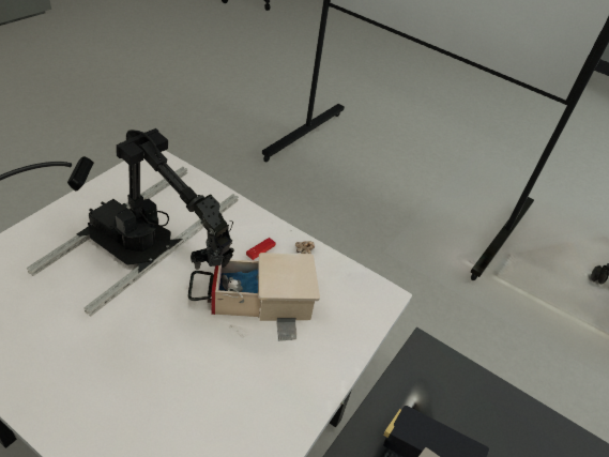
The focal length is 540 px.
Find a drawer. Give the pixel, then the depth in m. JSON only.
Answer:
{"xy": [225, 306], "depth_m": 1.371}

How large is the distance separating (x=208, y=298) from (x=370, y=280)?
0.46m

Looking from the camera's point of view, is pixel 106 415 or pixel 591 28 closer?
pixel 106 415

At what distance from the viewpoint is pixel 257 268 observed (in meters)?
1.43

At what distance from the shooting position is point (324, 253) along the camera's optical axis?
1601 millimetres

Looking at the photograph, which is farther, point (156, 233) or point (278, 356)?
point (156, 233)

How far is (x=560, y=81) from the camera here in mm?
2280

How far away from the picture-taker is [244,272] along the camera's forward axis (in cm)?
144.3

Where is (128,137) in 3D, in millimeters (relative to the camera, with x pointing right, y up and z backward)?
(-398, 206, -1243)

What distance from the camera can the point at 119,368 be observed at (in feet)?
4.10

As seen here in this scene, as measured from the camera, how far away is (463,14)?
238.8 centimetres

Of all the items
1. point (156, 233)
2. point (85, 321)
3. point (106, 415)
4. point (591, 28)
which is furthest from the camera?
point (591, 28)

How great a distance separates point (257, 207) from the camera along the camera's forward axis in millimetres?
1713

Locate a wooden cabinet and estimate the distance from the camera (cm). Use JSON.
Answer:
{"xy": [289, 291], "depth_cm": 134.0}

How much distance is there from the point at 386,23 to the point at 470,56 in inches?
17.57

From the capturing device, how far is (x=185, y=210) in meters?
1.66

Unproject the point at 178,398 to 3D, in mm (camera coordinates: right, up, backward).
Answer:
(-281, -379, -1212)

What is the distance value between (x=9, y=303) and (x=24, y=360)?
0.18m

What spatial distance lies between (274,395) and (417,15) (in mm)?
1961
